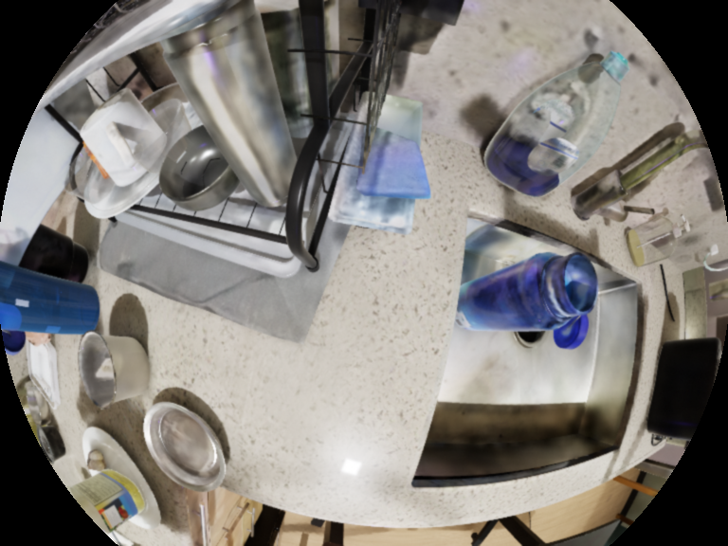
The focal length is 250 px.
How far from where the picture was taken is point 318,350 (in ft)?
0.92

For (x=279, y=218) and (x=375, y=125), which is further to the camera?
(x=279, y=218)

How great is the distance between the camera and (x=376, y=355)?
0.923 feet

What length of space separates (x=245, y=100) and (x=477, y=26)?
259 mm

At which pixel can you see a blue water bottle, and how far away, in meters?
[557, 300], 0.197 meters

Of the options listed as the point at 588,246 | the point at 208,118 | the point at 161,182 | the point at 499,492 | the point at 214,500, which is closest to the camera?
the point at 208,118

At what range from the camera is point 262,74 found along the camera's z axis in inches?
4.18

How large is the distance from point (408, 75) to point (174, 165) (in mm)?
312

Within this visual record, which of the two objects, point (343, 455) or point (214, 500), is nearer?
point (343, 455)

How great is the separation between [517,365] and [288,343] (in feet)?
1.48

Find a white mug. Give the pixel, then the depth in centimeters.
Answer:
[127,136], 16.9 centimeters

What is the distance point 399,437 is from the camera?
0.26 m

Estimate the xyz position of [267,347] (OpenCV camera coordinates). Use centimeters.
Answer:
(-11.4, 8.8, 27.6)

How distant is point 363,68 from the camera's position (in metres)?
0.24

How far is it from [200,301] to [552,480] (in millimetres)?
625

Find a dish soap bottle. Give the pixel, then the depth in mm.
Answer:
(544, 156), 243 mm

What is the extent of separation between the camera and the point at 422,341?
28.7cm

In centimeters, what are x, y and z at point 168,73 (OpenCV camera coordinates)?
(-34.4, -35.1, 24.7)

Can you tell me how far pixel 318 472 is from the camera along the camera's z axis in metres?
0.24

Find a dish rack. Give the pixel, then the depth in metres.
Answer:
(388,218), 0.240 metres

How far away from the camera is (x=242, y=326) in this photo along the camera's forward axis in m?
0.28
